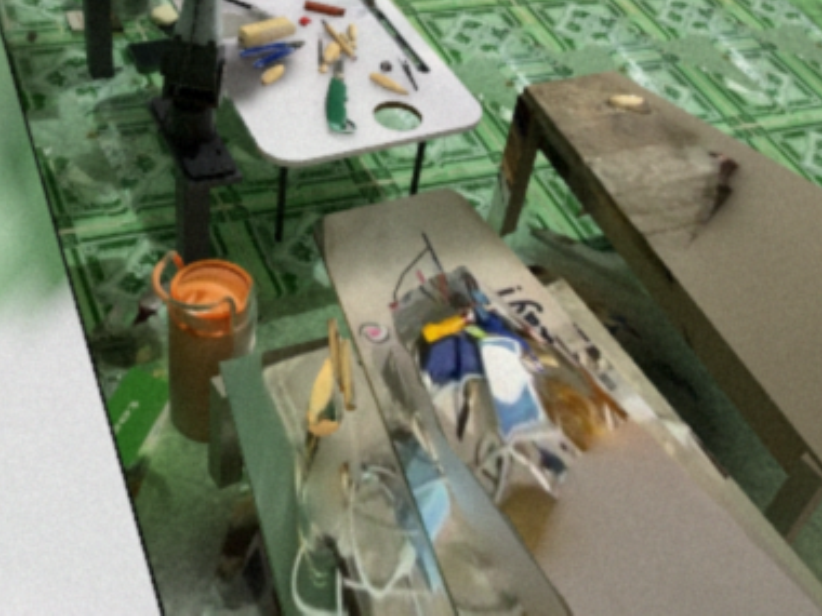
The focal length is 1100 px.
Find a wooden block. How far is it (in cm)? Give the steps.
Location: (280, 24)
Edges: (238, 38), (293, 24)
Apparent span = √((293 − 238)² + (38 − 24)²) = 57 px
Real span ≈ 10.1 cm
Distance from the camera = focal length × real span ÷ apparent span = 1100 × 10.1 ÷ 57 = 194.9 cm
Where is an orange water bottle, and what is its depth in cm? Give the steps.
Location: (193, 364)
Edges: (169, 349), (254, 338)
Apparent span = √((254 − 169)² + (349 − 338)²) = 86 px
Real span ≈ 11.4 cm
Distance from the camera = focal length × real span ÷ apparent span = 1100 × 11.4 ÷ 86 = 145.8 cm
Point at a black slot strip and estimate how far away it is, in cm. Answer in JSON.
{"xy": [386, 22], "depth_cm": 197.5}
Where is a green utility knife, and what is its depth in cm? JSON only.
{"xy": [332, 98], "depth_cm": 176.1}
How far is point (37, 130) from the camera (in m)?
2.00
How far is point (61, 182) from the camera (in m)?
1.91
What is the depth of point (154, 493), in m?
1.50
